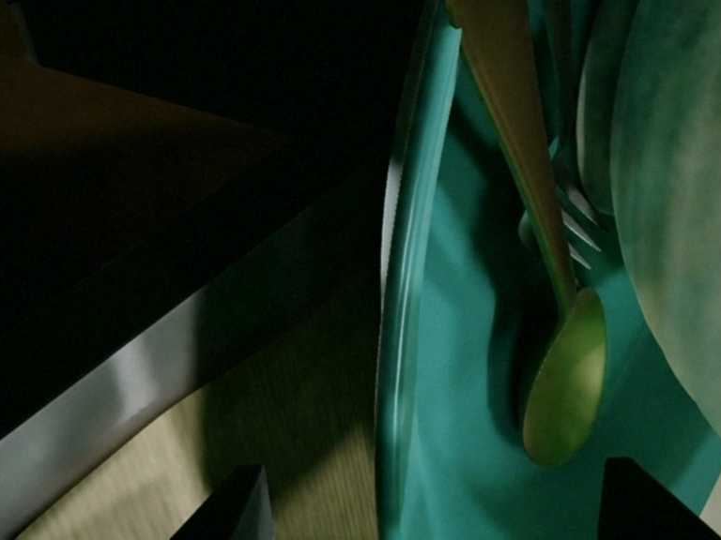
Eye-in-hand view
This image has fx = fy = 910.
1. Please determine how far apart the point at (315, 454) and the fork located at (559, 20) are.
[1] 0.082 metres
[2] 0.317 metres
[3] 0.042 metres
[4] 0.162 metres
1
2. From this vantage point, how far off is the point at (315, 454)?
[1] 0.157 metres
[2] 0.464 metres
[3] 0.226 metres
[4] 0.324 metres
1
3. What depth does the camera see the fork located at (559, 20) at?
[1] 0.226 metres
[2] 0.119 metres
2
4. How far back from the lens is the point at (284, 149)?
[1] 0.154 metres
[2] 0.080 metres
1
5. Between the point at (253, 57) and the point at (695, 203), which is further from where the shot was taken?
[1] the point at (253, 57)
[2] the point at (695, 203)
1
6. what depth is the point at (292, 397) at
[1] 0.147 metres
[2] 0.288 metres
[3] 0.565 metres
1
